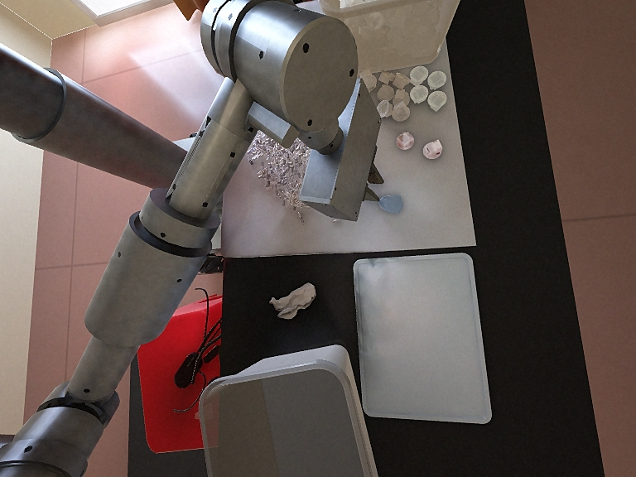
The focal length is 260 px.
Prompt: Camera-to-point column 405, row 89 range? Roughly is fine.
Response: Roughly 18 inches

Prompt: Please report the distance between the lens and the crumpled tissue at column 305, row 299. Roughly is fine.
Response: Roughly 18 inches

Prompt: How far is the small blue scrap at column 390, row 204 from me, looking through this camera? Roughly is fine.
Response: Roughly 17 inches

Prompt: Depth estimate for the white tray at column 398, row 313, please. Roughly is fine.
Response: Roughly 17 inches

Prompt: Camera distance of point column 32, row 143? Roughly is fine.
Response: Roughly 20 inches

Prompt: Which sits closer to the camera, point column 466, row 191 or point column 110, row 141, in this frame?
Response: Point column 466, row 191

